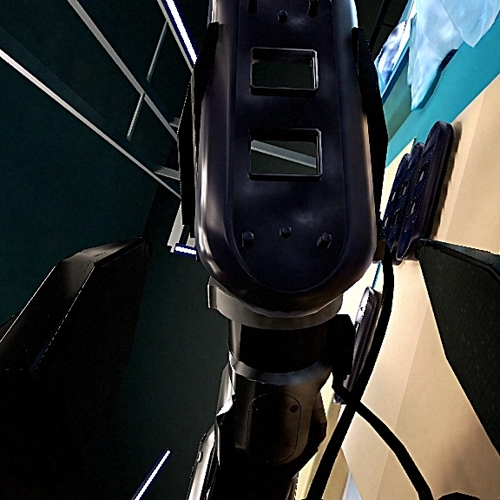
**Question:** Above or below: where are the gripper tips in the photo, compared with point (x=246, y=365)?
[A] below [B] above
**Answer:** [B]

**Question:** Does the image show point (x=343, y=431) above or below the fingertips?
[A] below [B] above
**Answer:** [A]

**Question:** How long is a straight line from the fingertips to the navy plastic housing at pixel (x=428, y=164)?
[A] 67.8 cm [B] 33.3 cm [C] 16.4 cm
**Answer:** [B]

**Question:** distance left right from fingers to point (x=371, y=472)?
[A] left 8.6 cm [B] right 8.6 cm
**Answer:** [B]

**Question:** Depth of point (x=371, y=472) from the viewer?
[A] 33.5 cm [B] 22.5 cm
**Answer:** [A]

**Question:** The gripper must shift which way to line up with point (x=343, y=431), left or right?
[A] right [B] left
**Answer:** [A]

